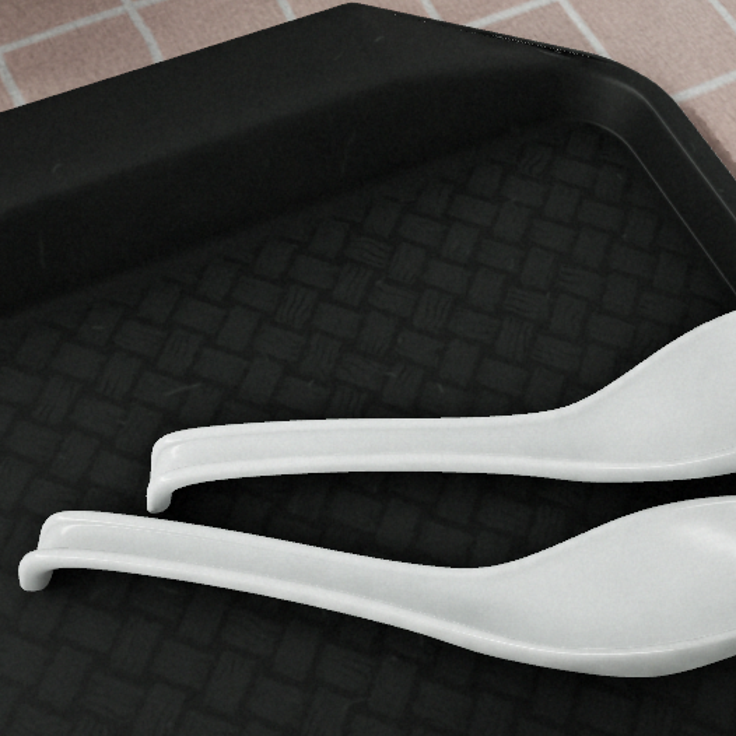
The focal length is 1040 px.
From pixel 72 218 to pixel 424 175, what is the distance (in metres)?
0.087

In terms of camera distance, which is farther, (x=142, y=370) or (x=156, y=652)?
(x=142, y=370)

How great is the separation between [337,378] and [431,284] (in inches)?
1.32

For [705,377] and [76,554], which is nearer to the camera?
[76,554]

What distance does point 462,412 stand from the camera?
0.769 ft

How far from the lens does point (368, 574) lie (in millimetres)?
210

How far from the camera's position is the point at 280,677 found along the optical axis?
208 mm

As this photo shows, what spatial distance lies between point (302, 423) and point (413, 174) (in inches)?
3.12

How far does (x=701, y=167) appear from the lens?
253 millimetres

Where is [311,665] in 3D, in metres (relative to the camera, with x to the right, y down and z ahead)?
(-0.011, 0.059, 0.209)

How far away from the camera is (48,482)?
226 millimetres

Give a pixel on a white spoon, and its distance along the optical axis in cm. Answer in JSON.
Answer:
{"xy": [700, 396], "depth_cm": 23.2}

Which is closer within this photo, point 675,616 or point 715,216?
point 675,616

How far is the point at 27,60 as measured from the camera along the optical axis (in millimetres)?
284

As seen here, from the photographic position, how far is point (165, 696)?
0.206 metres

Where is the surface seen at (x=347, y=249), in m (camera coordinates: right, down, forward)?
(-0.005, -0.029, 0.253)

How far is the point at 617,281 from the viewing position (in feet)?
0.822

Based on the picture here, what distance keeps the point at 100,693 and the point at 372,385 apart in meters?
0.085
